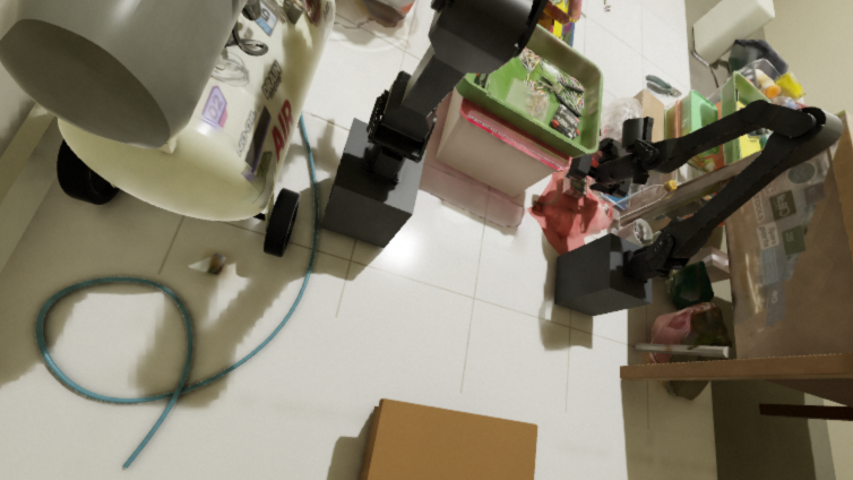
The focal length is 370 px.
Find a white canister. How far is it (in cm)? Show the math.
Position in the image: (737, 15)
Edge pixels: (721, 0), (751, 35)
Apparent span = sqrt((751 - 721)^2 + (35 - 0)^2) = 46 px
True span ≈ 20.6 cm
Depth = focal length * true span / apparent span = 370 * 20.6 / 46 = 165.7 cm
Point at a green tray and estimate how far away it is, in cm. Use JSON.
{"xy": [565, 62], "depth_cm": 90.3}
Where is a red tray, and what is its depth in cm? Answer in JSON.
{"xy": [553, 10], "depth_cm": 110.0}
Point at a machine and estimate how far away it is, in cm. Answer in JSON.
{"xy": [139, 44], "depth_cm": 27.4}
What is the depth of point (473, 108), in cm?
76.9
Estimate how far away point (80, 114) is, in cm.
32.4
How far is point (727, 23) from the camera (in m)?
1.562
